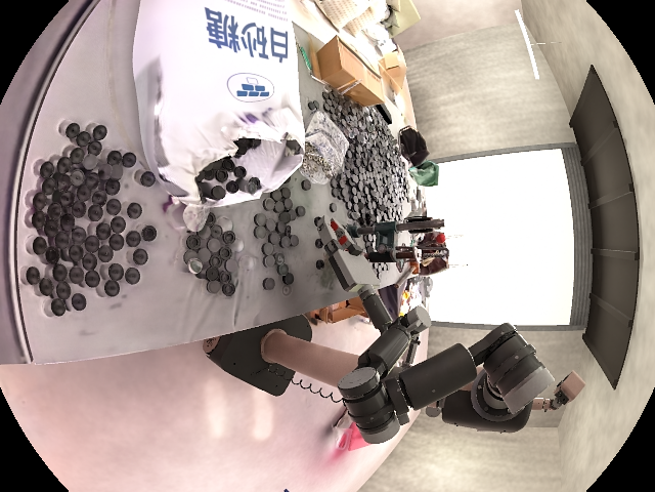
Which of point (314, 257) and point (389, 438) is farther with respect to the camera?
point (314, 257)

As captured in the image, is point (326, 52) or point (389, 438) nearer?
point (389, 438)

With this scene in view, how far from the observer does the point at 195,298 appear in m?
0.50

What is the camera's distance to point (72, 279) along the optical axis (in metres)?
0.28

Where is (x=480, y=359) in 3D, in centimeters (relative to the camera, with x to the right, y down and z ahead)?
(28.0, 20.7, 35.6)

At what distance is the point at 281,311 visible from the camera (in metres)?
0.69

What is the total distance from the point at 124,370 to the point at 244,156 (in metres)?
1.11

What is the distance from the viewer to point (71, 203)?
0.915ft

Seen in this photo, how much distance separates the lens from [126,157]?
368mm

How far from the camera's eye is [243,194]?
0.60 metres

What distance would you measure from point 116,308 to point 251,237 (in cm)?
38.1

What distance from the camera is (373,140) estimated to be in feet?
3.77

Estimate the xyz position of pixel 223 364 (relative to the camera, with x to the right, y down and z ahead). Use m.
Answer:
(-0.475, 0.540, 0.965)

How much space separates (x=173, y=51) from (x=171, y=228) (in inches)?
15.60

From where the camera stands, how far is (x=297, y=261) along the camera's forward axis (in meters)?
0.75

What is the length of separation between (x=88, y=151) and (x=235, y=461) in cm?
183.6
